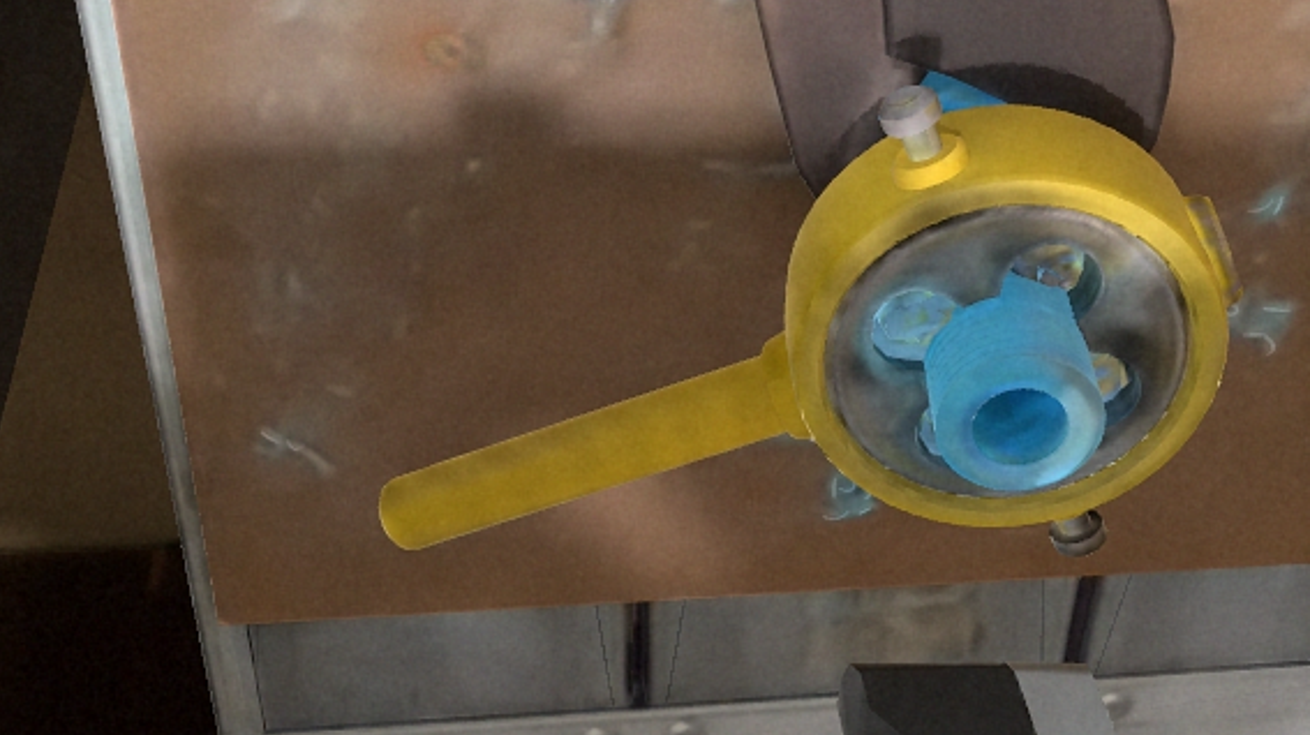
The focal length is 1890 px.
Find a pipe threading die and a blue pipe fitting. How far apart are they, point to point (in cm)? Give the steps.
Pipe threading die: pixel (862, 412), depth ≈ 26.2 cm
Blue pipe fitting: pixel (990, 421), depth ≈ 25.3 cm
Difference in the image plane ≈ 1.5 cm
Depth difference = 26.2 - 25.3 = 0.9 cm
Distance = sqrt(difference in the image plane^2 + depth difference^2) = sqrt(1.5^2 + 0.9^2) = 1.7 cm
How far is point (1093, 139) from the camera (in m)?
0.248
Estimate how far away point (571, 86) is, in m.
0.326
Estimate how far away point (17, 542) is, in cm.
137.3
